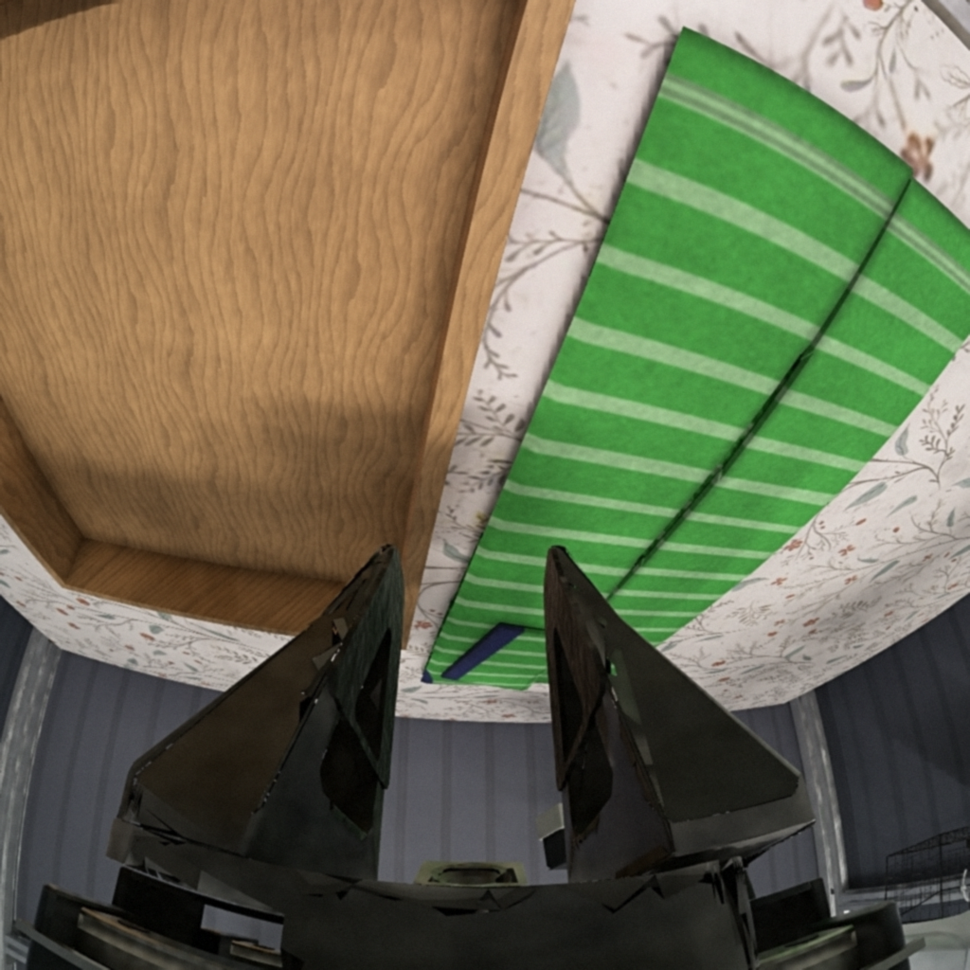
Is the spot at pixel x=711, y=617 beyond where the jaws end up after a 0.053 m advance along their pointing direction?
Yes.
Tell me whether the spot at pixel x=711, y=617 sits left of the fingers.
No.
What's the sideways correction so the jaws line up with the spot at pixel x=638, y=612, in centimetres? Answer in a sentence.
With respect to the gripper tips, the lateral displacement of the spot at pixel x=638, y=612 is 10.2 cm to the right.
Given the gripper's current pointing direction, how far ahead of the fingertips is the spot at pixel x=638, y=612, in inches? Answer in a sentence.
The axial distance from the jaws to the spot at pixel x=638, y=612 is 4.4 in.
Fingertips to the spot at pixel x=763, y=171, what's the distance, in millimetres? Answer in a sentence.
The distance from the fingertips to the spot at pixel x=763, y=171 is 130 mm.
